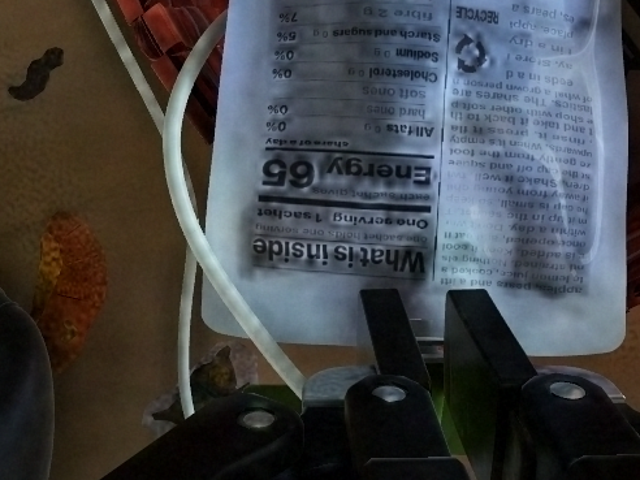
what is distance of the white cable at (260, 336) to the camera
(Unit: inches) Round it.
7 in.

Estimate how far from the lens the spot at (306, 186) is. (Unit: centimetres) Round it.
18 cm.

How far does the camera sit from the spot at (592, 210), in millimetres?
183 mm.

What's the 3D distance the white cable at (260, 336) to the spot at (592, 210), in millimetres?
68 mm.

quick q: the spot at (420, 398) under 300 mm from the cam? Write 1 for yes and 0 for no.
1

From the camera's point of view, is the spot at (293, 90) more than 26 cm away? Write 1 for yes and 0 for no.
0

